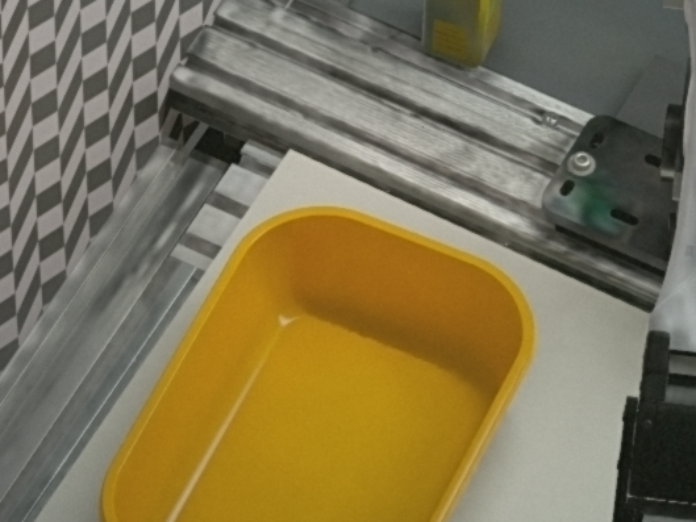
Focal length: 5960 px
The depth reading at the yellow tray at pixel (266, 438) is 10 feet.
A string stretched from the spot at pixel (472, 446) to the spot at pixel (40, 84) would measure 1 foot.
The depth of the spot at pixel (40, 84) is 10 feet.
